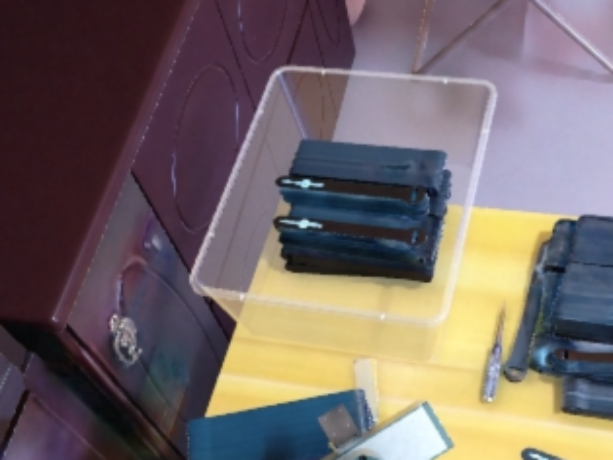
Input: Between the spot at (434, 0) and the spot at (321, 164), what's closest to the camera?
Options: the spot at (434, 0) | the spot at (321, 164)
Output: the spot at (321, 164)
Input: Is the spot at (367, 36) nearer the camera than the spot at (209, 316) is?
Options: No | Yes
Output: No
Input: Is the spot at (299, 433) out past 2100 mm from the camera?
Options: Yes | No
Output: No
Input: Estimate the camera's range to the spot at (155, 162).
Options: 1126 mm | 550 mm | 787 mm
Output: 1126 mm
